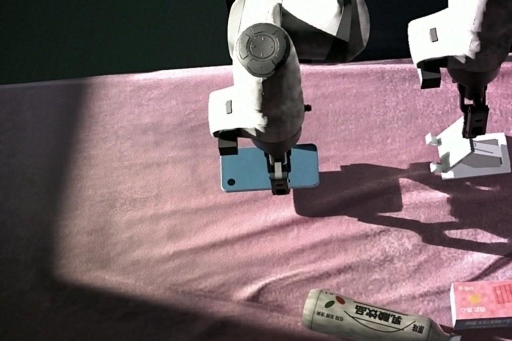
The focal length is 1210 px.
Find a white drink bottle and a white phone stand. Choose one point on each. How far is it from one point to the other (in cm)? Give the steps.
White drink bottle: pixel (431, 340), depth ~ 169.6 cm
White phone stand: pixel (471, 156), depth ~ 186.1 cm
Offset in the image plane ~ 27.5 cm
Depth offset = 186.1 - 169.6 = 16.5 cm
Straight-line distance = sqrt(offset in the image plane**2 + depth offset**2) = sqrt(27.5**2 + 16.5**2) = 32.1 cm
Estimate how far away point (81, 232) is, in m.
1.839
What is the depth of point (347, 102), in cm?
191.2
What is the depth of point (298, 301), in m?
1.784
